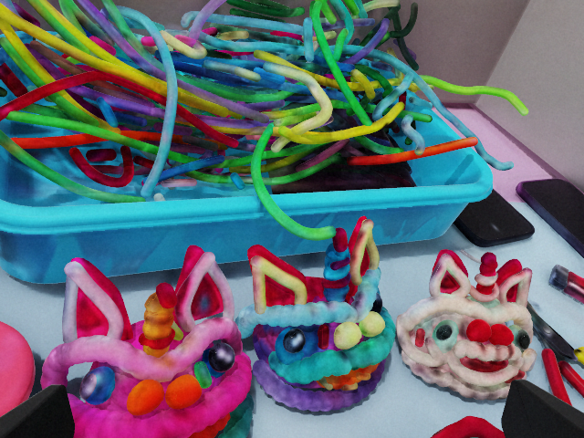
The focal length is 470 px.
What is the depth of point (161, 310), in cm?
20.9
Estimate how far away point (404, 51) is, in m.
0.475
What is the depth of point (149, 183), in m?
0.296
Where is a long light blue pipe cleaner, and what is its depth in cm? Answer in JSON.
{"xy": [373, 54], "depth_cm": 39.9}
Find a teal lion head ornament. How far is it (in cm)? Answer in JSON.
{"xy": [312, 334], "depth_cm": 25.8}
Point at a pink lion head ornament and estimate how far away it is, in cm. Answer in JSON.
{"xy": [173, 398], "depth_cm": 20.6}
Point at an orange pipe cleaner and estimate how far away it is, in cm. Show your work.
Pixel: (398, 158)
Endpoints: (332, 163), (476, 144)
Size in pixels = √((476 - 332)² + (163 - 144)²) = 145 px
Real size ≈ 11.8 cm
Depth = focal length · real size / size in pixels = 470 · 11.8 / 145 = 38.2 cm
